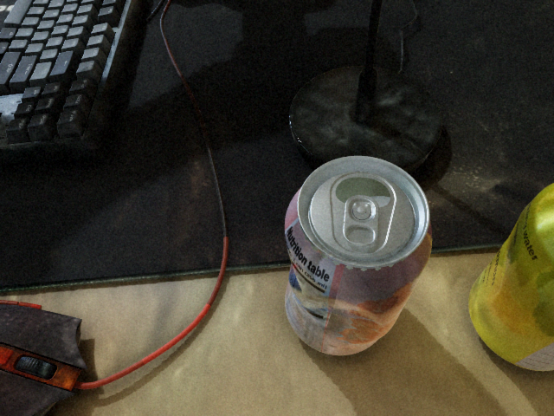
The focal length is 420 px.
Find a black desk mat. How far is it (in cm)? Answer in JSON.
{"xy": [139, 182], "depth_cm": 33.5}
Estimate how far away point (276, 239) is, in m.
0.30
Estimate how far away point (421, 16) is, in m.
0.44
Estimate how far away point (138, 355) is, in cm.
26.3
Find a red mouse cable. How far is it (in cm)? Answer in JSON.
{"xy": [112, 377], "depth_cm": 24.5}
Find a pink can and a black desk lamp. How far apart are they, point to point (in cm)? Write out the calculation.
Pink can: at (355, 289), depth: about 16.7 cm
Black desk lamp: at (391, 109), depth: about 34.0 cm
Gap in the image plane: about 12.8 cm
Depth gap = 34.0 - 16.7 = 17.3 cm
Total distance = sqrt(gap in the image plane^2 + depth gap^2) = sqrt(12.8^2 + 17.3^2) = 21.5 cm
